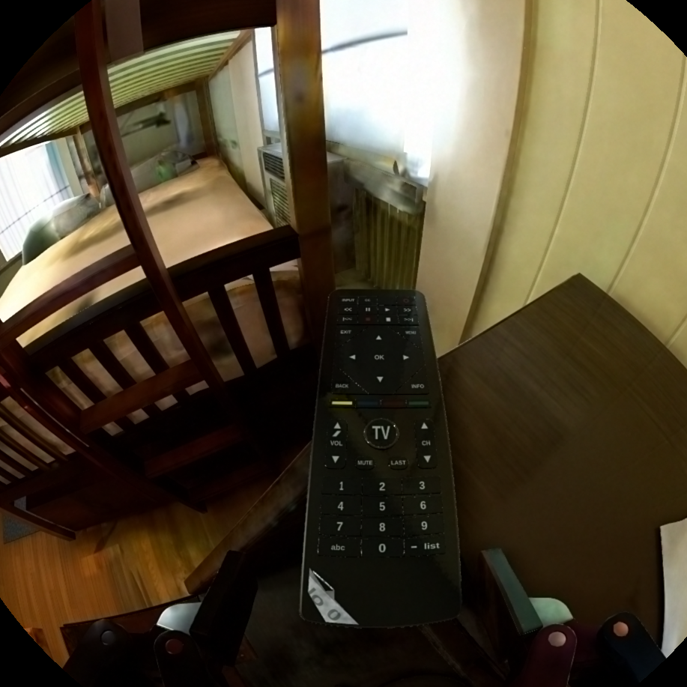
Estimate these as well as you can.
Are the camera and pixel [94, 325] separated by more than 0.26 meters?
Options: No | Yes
Yes
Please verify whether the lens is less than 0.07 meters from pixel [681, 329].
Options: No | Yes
No
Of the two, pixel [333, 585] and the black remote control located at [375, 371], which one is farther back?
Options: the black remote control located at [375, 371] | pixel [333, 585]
the black remote control located at [375, 371]
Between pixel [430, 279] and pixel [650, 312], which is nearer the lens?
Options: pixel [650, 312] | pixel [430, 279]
pixel [650, 312]
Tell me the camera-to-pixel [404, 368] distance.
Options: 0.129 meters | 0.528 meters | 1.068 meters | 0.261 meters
0.129 meters
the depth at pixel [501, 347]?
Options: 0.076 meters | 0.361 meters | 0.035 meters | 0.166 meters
0.166 meters
